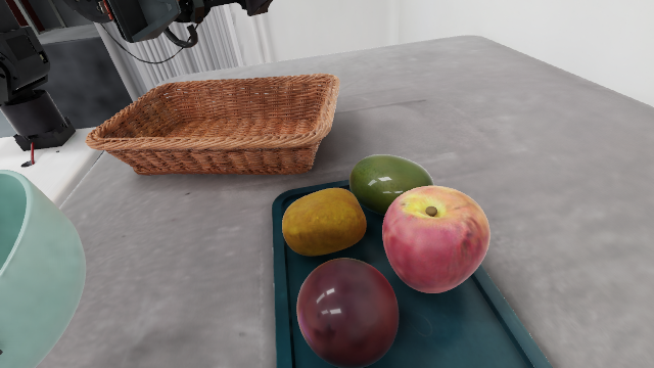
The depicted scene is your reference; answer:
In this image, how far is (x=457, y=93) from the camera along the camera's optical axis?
523mm

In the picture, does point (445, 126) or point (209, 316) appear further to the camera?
point (445, 126)

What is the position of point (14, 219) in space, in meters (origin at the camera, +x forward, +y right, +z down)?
(0.186, -0.183, 0.021)

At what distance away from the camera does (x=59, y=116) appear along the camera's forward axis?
0.499 meters

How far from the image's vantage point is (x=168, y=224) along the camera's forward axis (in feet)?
1.094

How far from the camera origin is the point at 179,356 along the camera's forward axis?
222 millimetres

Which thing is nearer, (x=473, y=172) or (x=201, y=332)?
(x=201, y=332)

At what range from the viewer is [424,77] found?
59.4cm

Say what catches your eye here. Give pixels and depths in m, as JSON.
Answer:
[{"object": "brown wicker basket", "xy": [243, 138], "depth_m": 0.338}, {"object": "golden yellow fruit", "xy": [345, 223], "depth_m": 0.246}, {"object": "dark purple fruit", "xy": [330, 314], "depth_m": 0.168}]

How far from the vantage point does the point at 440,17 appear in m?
0.949

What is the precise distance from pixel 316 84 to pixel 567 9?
1.471 ft

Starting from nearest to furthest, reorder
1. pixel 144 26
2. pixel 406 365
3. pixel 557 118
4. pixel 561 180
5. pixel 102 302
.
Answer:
pixel 406 365 < pixel 102 302 < pixel 144 26 < pixel 561 180 < pixel 557 118

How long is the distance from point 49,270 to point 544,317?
289 millimetres

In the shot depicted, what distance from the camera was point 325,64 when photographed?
70.9 centimetres

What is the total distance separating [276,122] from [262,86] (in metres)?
0.061

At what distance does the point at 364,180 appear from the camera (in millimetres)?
287

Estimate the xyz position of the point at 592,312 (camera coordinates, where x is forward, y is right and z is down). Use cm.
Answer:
(21.9, 18.4, 8.9)

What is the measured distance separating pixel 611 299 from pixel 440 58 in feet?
1.846
